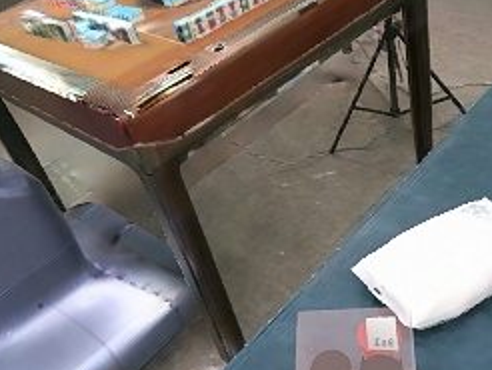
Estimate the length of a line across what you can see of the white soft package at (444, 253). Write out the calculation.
Actual span ≈ 9.5 cm
Opposite edges: (425, 222), (475, 305)
Span in pixels = √((475 − 425)² + (305 − 222)²) = 97 px
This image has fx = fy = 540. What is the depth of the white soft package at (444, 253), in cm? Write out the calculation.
Depth = focal length × actual span / span in pixels = 540 × 9.5 / 97 = 52.9 cm
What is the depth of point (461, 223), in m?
0.539
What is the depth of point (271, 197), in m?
1.879
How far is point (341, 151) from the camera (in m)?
2.025
